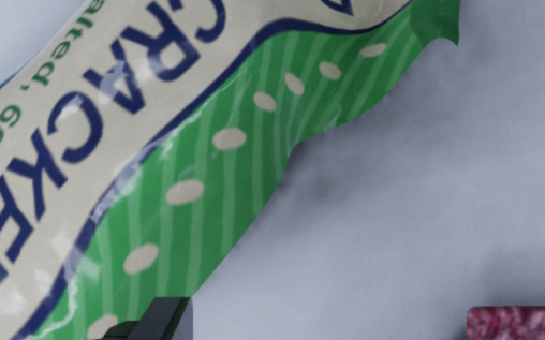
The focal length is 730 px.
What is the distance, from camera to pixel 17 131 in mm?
168

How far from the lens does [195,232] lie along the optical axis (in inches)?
6.85

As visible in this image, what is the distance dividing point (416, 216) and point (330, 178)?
0.086 ft

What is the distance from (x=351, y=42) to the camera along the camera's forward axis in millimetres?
190

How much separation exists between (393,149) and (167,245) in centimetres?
7.2

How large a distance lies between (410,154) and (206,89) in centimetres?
6.9

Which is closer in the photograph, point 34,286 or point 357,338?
point 34,286

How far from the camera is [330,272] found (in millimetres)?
208

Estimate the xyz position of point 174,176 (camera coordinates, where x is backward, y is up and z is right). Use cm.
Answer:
(-16.6, -0.1, -2.2)

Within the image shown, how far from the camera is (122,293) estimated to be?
0.17 m

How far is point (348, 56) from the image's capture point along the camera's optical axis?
0.620 feet

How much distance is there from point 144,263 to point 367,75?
2.85 inches

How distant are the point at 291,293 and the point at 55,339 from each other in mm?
67

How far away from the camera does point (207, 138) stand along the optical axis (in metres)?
0.17

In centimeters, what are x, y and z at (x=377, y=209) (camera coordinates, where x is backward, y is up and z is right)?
(-20.7, -1.1, 2.9)

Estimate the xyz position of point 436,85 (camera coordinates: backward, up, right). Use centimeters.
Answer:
(-20.5, 2.4, 4.6)

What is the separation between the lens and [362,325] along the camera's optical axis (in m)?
0.21

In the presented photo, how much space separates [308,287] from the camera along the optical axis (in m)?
0.21

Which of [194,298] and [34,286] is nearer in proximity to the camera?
[34,286]

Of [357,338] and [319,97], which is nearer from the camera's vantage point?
[319,97]

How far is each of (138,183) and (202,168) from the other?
0.01 m
